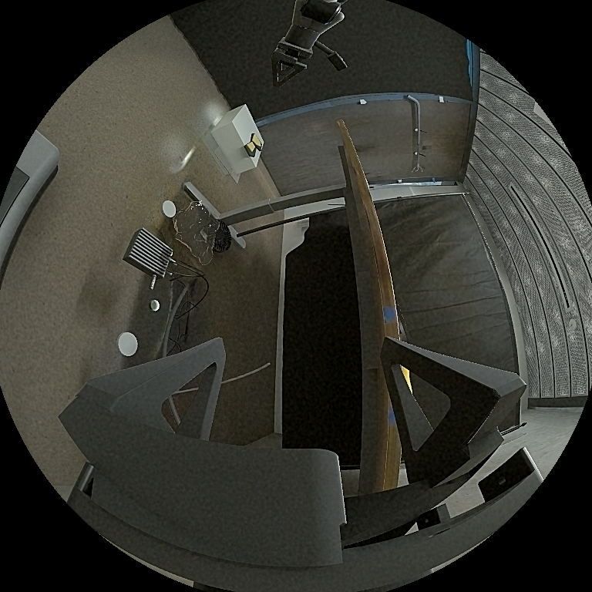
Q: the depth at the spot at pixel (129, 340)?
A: It's about 38.8 cm away.
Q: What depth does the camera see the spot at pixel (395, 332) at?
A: The camera is 32.3 cm from the spot at pixel (395, 332).
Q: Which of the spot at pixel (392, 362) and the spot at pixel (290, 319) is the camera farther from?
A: The spot at pixel (290, 319), it's more distant.
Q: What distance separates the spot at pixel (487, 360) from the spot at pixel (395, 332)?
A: That's roughly 98.6 cm.
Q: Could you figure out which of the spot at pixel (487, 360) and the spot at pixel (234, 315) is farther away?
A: The spot at pixel (234, 315).
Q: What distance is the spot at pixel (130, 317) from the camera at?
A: 64.7 cm from the camera.
